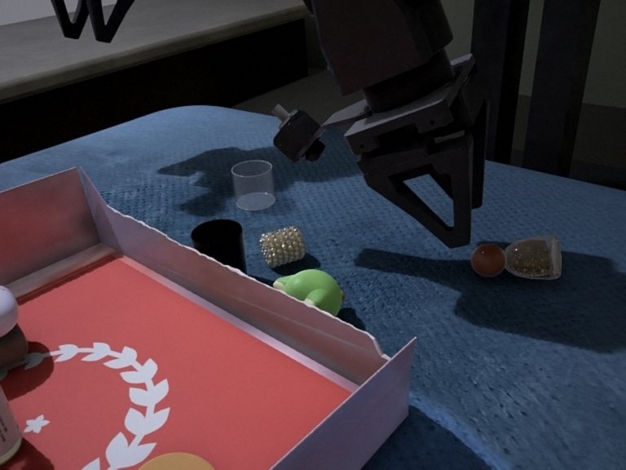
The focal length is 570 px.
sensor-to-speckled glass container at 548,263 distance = 37.9 cm
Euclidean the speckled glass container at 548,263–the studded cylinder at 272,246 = 19.1 cm
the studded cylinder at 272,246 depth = 41.5 cm
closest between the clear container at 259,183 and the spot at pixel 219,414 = the spot at pixel 219,414
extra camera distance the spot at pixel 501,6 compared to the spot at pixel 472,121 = 42.5 cm
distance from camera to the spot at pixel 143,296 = 40.2 cm
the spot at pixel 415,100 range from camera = 33.5 cm
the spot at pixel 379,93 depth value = 34.1 cm
